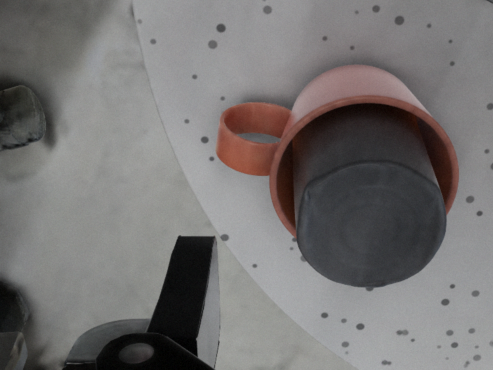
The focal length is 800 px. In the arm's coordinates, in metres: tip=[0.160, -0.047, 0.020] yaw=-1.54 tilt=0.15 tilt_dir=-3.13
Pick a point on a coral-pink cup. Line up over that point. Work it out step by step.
Coral-pink cup: at (273, 160)
Where the gripper would land: (374, 43)
Gap right in the image ≈ -0.034 m
Gap up in the image ≈ -0.021 m
Image right, in the arm's axes = (cos(yaw), sin(yaw)) = (cos(-1.54), sin(-1.54)) = (0.031, -1.000)
Image up, in the arm's axes = (-sin(yaw), cos(yaw)) = (1.000, 0.031)
Move = gap right * image right + gap up * image up = -0.034 * (0.031, -1.000) + (-0.021) * (1.000, 0.031) = (-0.022, 0.033) m
Target = tip + move = (0.160, -0.047) + (-0.022, 0.033) = (0.138, -0.014) m
Length of the move = sqrt((-0.022)^2 + 0.033^2) = 0.040 m
Already lined up (within 0.02 m)? 0.040 >= 0.02, so no
